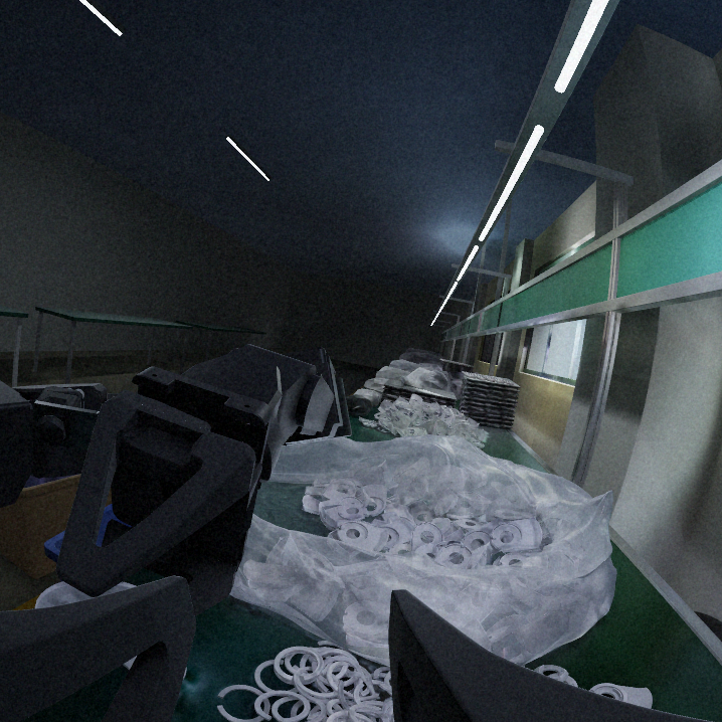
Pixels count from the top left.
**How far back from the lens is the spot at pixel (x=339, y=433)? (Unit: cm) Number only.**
52.4

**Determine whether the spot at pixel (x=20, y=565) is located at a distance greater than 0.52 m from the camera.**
Yes.

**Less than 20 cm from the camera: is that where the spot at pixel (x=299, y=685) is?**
No.

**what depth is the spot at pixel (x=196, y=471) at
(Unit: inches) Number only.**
5.1

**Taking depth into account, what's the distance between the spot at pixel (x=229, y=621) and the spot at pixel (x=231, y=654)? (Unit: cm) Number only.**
5.5

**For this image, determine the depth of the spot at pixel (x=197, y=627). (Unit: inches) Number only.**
13.9

